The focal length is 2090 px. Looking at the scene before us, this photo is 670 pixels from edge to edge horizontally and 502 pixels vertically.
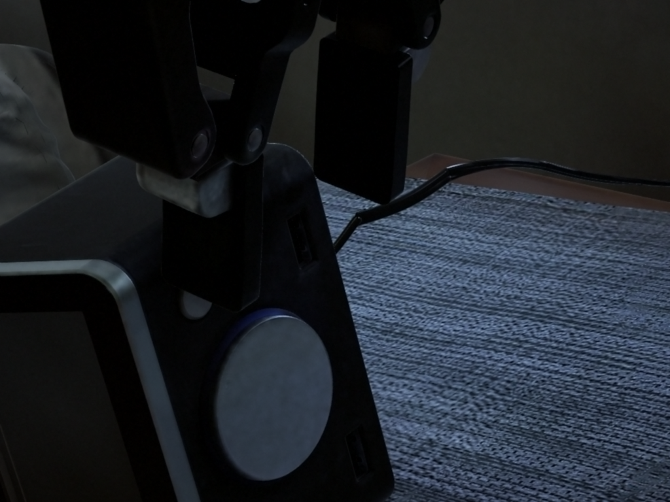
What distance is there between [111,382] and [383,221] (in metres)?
0.265

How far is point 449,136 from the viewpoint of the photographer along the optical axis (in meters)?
0.921

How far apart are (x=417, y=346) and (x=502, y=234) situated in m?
0.075

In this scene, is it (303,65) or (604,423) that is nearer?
(604,423)

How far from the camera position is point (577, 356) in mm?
585

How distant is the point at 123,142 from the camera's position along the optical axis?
1.301 ft

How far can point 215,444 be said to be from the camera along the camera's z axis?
0.475 meters

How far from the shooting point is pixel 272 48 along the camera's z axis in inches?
15.89

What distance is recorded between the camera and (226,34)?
1.374ft

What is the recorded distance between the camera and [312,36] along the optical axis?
980 millimetres

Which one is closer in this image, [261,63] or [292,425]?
[261,63]

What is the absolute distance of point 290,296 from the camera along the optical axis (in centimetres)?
49.2

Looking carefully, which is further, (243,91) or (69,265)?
(69,265)

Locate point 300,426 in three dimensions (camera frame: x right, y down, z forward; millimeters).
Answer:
(-8, 41, 493)

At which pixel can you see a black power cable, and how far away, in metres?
(418,191), 0.590 metres

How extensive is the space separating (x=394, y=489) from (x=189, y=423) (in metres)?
0.089

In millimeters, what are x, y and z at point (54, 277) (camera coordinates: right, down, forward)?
(-61, 6, 456)

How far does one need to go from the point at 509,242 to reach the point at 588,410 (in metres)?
0.125
